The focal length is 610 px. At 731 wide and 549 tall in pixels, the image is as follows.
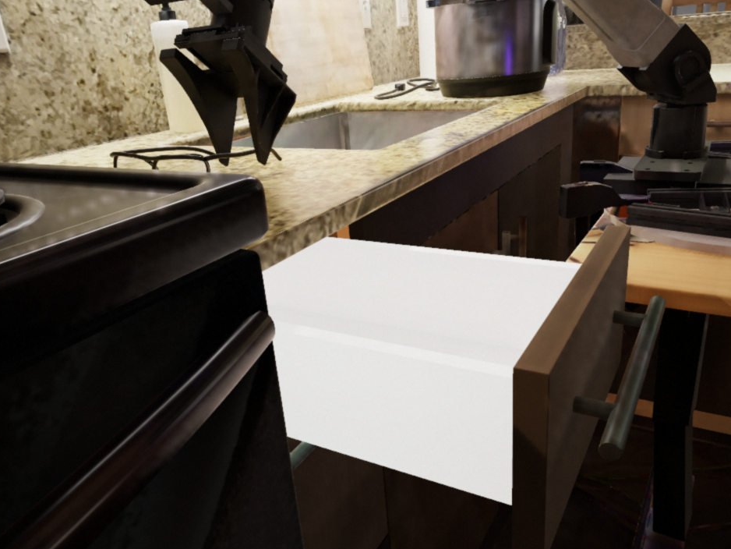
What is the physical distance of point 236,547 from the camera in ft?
1.14

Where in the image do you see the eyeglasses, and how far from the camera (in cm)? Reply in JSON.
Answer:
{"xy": [171, 164], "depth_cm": 60.8}

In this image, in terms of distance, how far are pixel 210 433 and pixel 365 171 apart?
37.8 centimetres

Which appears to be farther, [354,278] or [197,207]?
[354,278]

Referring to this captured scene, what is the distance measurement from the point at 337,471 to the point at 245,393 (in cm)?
32.6

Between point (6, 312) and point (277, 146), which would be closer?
point (6, 312)

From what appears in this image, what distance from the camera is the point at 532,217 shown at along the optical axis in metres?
1.16

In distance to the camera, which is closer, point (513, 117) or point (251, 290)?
point (251, 290)

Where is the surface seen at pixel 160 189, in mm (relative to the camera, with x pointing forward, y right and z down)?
(353, -117, -49)

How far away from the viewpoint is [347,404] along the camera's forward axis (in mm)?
409

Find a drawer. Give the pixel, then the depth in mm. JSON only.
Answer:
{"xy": [368, 321], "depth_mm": 604}

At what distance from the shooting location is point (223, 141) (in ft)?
2.10

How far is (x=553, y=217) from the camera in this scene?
4.265ft

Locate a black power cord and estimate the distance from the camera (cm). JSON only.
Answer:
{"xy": [400, 87], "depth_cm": 150.0}

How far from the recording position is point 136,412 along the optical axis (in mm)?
276

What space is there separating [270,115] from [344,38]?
922 mm

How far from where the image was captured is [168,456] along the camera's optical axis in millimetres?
247

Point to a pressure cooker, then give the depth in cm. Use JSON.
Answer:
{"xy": [506, 33], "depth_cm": 115.3}

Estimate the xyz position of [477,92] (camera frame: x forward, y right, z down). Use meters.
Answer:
(1.212, 0.222, -0.360)

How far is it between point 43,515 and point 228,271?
0.14 metres

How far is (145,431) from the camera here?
0.24 meters
